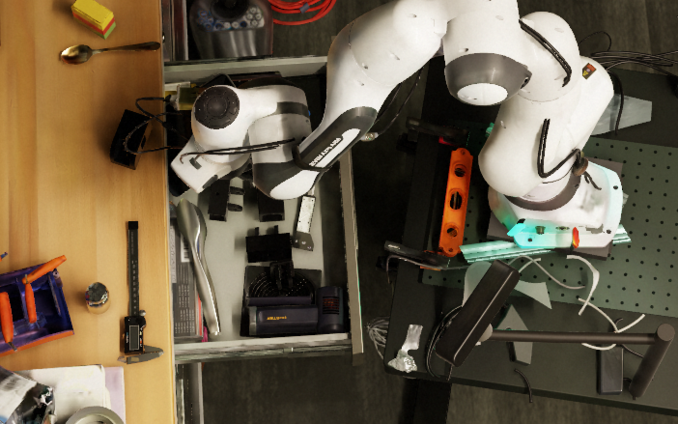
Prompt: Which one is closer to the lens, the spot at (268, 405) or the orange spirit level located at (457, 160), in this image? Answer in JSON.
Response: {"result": "orange spirit level located at (457, 160)"}

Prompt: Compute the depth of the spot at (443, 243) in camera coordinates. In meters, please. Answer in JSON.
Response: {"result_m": 3.45}

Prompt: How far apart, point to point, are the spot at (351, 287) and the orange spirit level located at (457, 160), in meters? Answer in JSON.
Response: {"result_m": 0.29}

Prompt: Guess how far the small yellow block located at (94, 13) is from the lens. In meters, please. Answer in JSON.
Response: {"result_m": 3.43}

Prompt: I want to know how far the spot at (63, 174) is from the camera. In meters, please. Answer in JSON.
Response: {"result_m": 3.40}

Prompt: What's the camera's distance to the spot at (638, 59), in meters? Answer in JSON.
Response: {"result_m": 3.59}

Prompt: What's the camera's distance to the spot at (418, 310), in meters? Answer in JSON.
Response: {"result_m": 3.46}

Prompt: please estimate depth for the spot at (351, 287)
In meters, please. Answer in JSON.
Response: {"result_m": 3.42}

